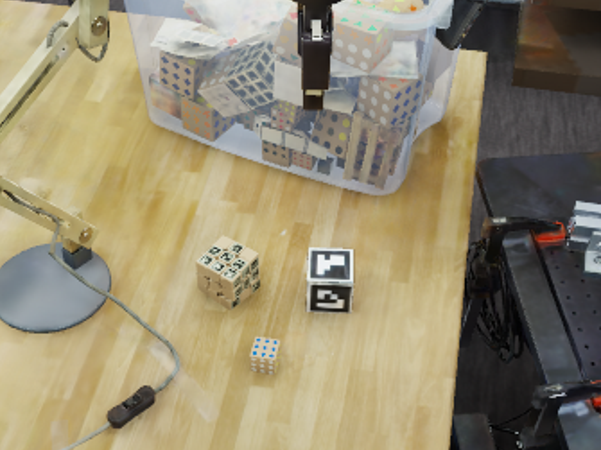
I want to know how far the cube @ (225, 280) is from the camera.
Depth: 108 cm.
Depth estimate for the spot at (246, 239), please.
I'd say 121 cm.
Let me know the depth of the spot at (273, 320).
The depth is 111 cm.
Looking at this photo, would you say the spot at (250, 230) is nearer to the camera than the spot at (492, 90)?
Yes
